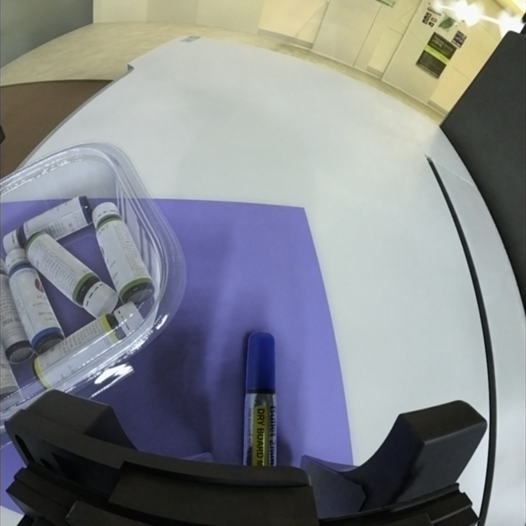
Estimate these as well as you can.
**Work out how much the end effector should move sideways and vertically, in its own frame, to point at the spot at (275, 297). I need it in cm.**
right by 1.3, up by 8.0

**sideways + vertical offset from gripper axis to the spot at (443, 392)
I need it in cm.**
right by 17.1, down by 1.3

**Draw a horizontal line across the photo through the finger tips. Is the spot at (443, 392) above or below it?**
above

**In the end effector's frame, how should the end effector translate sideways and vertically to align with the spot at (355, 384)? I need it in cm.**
right by 7.2, up by 1.8

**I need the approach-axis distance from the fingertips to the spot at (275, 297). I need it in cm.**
7.9

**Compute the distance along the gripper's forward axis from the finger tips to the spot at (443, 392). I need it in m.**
0.060

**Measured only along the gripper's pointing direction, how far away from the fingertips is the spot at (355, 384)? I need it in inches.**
2.1

